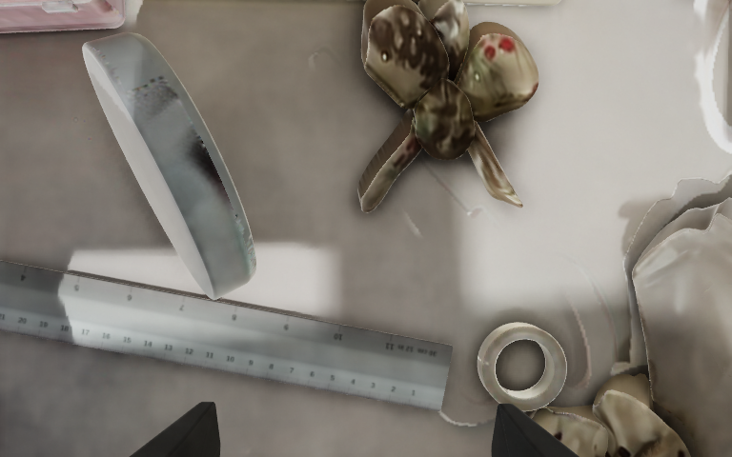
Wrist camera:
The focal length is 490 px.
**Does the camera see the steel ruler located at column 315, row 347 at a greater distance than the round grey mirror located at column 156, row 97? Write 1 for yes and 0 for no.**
1

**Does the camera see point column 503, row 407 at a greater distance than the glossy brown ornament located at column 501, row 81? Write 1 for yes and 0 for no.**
0

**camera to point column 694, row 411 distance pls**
About 21.5 centimeters from the camera.

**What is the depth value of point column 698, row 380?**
It's roughly 21.7 centimeters from the lens.

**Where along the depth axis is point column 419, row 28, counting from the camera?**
It's about 22.3 centimeters away.

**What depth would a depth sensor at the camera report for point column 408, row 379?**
It's 23.6 centimeters away.

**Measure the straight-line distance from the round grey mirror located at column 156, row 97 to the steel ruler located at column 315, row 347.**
Estimated: 13.9 centimeters.

